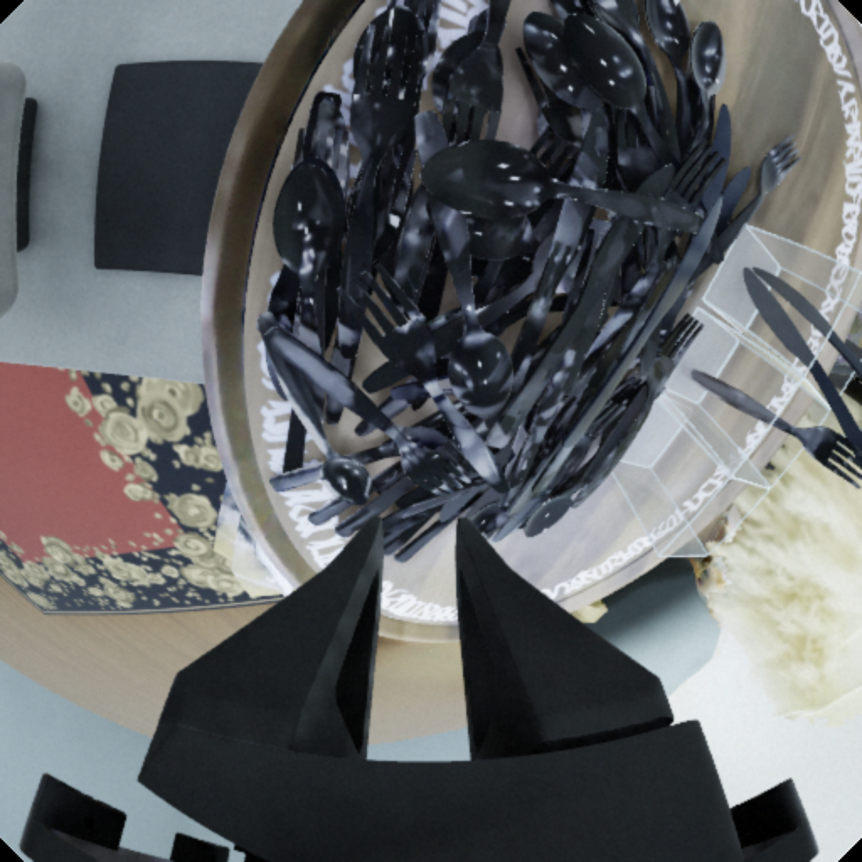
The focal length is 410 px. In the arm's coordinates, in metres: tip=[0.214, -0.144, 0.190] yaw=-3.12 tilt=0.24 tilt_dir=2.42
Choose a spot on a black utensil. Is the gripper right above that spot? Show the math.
Black utensil: pixel (482, 312)
Going straight down, the gripper lands at: (378, 334)
Offset right in the image ≈ 0.046 m
Offset up in the image ≈ 0.026 m
Image right, in the arm's axes = (cos(yaw), sin(yaw)) = (cos(-3.12), sin(-3.12)) = (-1.000, -0.022)
Image up, in the arm's axes = (-sin(yaw), cos(yaw)) = (0.022, -1.000)
Move = offset right · image right + offset up · image up = 0.046 · (-1.000, -0.022) + 0.026 · (0.022, -1.000) = (-0.045, -0.027) m
Target = tip + move = (0.214, -0.144) + (-0.045, -0.027) = (0.169, -0.171) m
Length of the move = √((-0.045)² + (-0.027)²) = 0.052 m
Lined up (within 0.02 m)? 0.052 ≥ 0.02, so no
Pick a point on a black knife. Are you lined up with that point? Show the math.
Black knife: pixel (623, 241)
Going straight down, the gripper lands at: (378, 334)
Offset right in the image ≈ 0.107 m
Offset up in the image ≈ 0.068 m
Image right, in the arm's axes = (cos(yaw), sin(yaw)) = (cos(-3.12), sin(-3.12)) = (-1.000, -0.022)
Image up, in the arm's axes = (-sin(yaw), cos(yaw)) = (0.022, -1.000)
Move = offset right · image right + offset up · image up = 0.107 · (-1.000, -0.022) + 0.068 · (0.022, -1.000) = (-0.106, -0.070) m
Target = tip + move = (0.214, -0.144) + (-0.106, -0.070) = (0.108, -0.214) m
Length of the move = √((-0.106)² + (-0.070)²) = 0.127 m
Lined up (within 0.02 m)? 0.127 ≥ 0.02, so no
